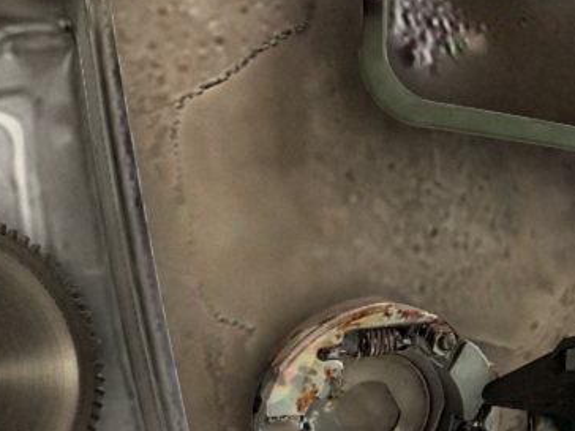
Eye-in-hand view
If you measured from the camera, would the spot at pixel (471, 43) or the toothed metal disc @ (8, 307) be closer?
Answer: the toothed metal disc @ (8, 307)
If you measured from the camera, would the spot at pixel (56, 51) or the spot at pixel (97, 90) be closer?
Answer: the spot at pixel (97, 90)
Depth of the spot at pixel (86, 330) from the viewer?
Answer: 19.8cm
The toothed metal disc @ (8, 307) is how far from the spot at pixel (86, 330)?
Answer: 3.1cm
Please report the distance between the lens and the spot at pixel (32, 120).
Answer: 20.2cm
